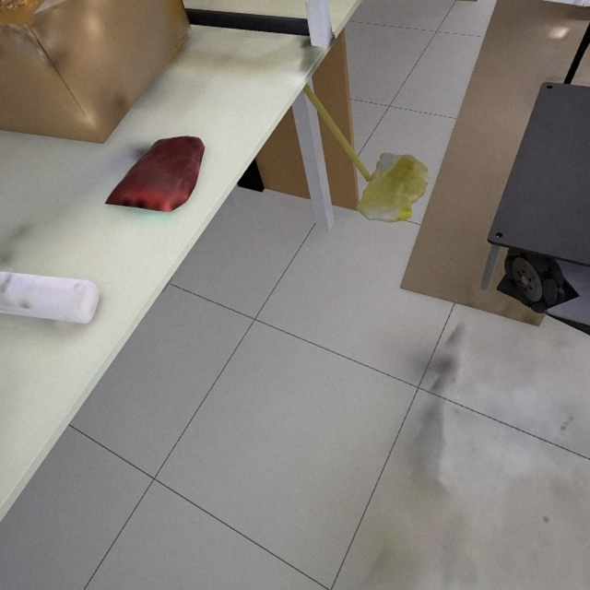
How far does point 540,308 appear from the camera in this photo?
3.583ft

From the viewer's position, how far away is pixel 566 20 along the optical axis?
69.37 inches

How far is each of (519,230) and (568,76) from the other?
0.801 meters

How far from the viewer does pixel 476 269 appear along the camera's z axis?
4.171 ft

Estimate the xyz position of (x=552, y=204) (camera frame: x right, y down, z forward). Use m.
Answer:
(0.506, -0.178, 0.935)

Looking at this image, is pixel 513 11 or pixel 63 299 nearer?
pixel 63 299

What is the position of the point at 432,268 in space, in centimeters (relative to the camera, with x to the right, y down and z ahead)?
(37.5, -7.2, 129.6)

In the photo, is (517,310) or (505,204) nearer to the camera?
(505,204)

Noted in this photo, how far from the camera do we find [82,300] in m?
0.392

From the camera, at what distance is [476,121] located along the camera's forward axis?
1566mm

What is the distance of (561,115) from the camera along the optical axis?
3.464ft

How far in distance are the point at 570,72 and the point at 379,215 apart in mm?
1120

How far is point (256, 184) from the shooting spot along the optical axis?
1548 millimetres

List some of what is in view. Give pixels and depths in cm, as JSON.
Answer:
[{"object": "white tube roll", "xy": [36, 290], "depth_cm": 39.7}, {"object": "yellow duster", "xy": [377, 201], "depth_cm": 69.5}]

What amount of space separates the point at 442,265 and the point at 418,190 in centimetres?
65.1

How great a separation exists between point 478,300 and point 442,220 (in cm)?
28.1

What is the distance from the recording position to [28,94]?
0.507m

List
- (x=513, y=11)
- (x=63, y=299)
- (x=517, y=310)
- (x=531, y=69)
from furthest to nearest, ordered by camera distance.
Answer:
(x=513, y=11)
(x=531, y=69)
(x=517, y=310)
(x=63, y=299)
